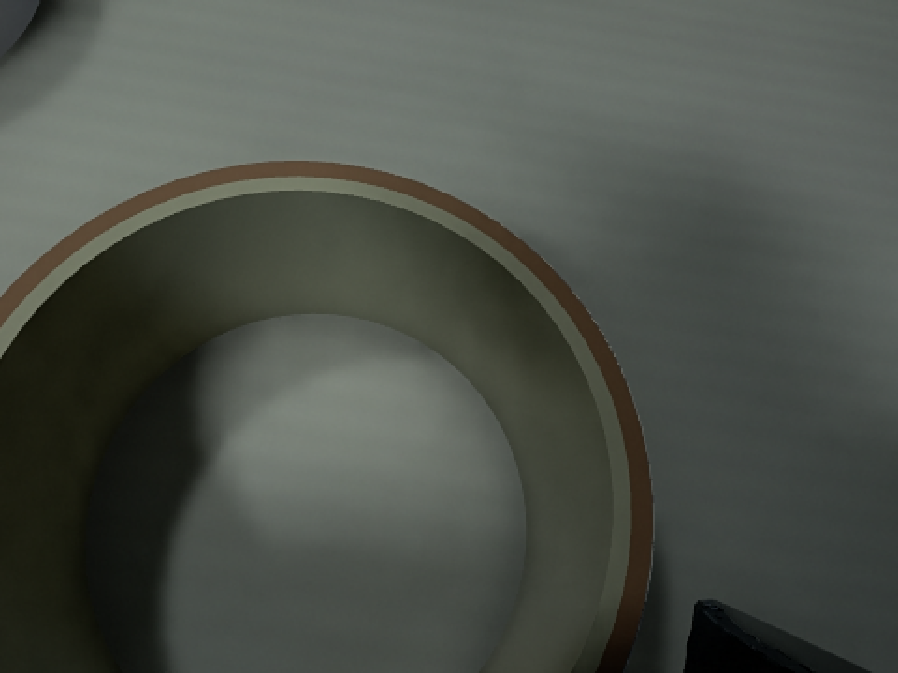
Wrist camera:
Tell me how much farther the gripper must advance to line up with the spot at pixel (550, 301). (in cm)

1.6

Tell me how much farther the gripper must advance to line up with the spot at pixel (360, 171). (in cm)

2.9

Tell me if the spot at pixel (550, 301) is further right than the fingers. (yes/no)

Yes

